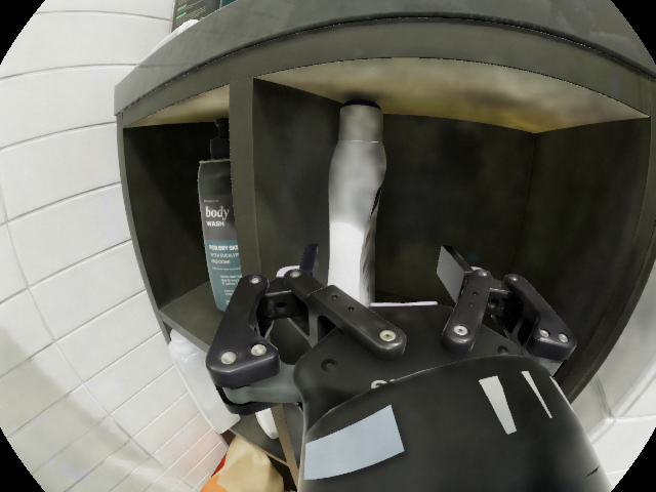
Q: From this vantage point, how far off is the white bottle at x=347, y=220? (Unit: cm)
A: Roughly 16.7 centimetres
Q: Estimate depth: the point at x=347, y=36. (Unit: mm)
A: Roughly 85 millimetres
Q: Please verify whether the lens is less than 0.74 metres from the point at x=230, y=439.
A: Yes
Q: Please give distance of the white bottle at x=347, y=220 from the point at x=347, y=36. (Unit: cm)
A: Roughly 11.0 centimetres
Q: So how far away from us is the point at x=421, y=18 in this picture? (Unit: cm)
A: Roughly 6.9 centimetres
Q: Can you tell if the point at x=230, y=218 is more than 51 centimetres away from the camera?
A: No
